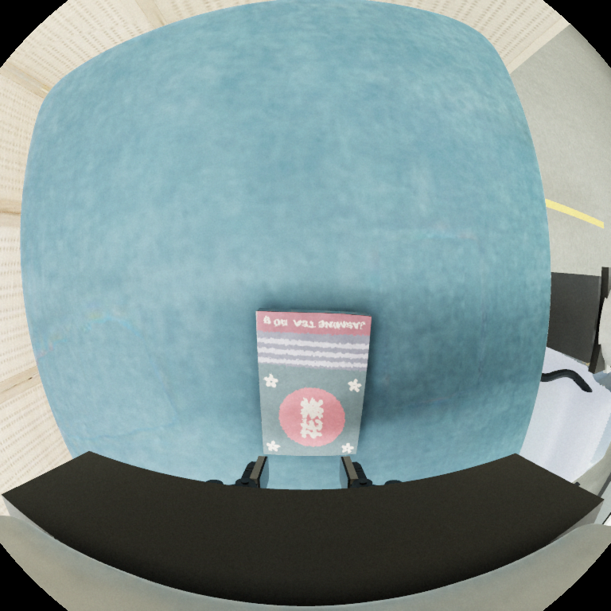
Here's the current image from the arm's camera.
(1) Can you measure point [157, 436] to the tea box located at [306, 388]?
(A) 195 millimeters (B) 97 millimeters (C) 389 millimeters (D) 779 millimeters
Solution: (A) 195 millimeters
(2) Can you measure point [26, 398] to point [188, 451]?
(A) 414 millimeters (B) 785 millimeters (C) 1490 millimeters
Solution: (B) 785 millimeters
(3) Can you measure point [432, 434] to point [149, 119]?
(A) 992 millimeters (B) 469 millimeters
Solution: (B) 469 millimeters
